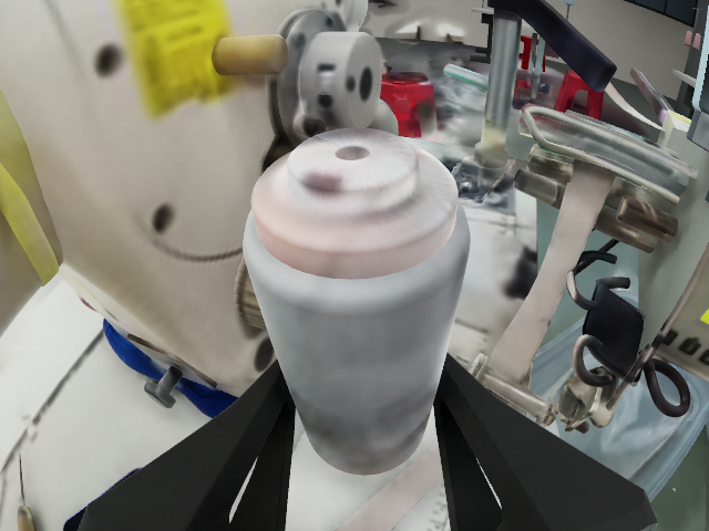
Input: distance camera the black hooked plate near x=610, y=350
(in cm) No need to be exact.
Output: Approx. 13 cm
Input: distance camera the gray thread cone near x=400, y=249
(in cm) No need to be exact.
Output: Approx. 5 cm
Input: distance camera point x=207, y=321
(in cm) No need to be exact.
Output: Approx. 13 cm
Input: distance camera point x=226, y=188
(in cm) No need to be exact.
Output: Approx. 12 cm
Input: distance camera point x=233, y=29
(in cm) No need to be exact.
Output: Approx. 10 cm
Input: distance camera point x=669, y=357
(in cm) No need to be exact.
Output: Approx. 12 cm
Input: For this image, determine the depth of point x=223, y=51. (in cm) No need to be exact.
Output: Approx. 9 cm
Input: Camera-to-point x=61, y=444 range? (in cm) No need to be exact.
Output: Approx. 16 cm
